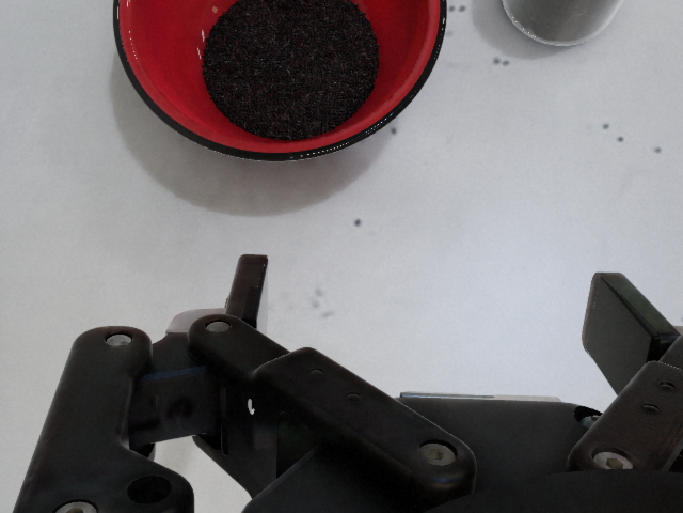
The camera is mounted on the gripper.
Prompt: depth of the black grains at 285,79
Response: 39.4 centimeters

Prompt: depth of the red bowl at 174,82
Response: 37.9 centimeters

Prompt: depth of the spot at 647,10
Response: 41.7 centimeters

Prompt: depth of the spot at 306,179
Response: 39.4 centimeters

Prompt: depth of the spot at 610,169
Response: 39.5 centimeters

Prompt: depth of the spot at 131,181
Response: 39.4 centimeters

